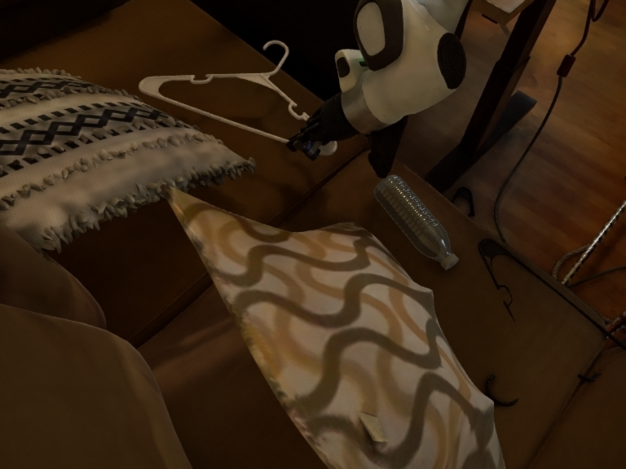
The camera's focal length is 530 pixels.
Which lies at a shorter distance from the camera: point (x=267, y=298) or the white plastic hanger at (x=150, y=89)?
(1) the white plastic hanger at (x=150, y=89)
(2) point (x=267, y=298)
(2) point (x=267, y=298)
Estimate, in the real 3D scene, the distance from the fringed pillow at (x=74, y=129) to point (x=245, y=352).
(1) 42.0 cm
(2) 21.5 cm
(1) 42.0 cm
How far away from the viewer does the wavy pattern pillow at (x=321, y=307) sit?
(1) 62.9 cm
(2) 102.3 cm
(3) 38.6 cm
(1) 62.9 cm
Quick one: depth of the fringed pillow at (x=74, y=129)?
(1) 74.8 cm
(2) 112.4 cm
(1) 74.8 cm
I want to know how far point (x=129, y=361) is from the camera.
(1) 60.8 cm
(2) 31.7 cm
(1) 60.8 cm
